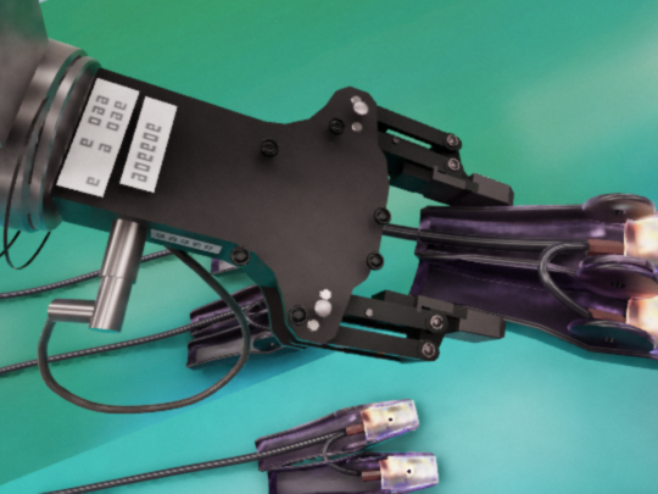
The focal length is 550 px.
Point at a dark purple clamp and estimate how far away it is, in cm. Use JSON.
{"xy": [544, 273], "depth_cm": 20.1}
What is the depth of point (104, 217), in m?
0.161
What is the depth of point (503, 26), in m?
0.501
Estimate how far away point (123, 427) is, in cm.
43.2
